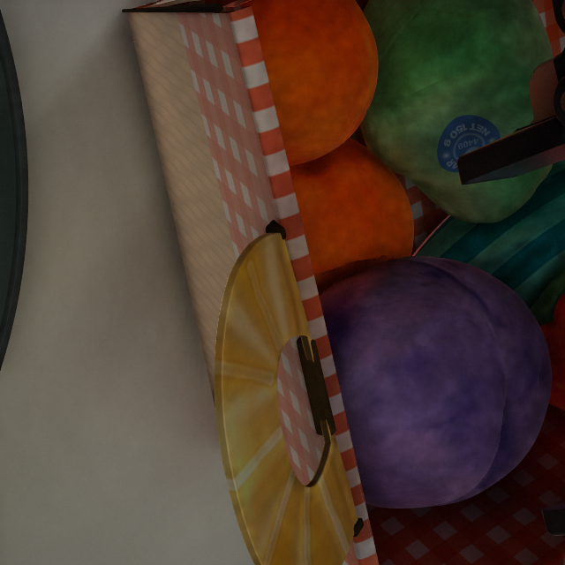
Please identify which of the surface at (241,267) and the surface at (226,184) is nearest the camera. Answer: the surface at (241,267)
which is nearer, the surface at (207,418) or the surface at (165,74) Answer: the surface at (165,74)
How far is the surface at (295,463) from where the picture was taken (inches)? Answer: 13.4 inches
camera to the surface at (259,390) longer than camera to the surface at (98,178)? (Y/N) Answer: N
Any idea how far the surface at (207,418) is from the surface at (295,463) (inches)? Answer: 2.7 inches
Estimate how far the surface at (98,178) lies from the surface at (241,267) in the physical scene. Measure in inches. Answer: 4.4 inches
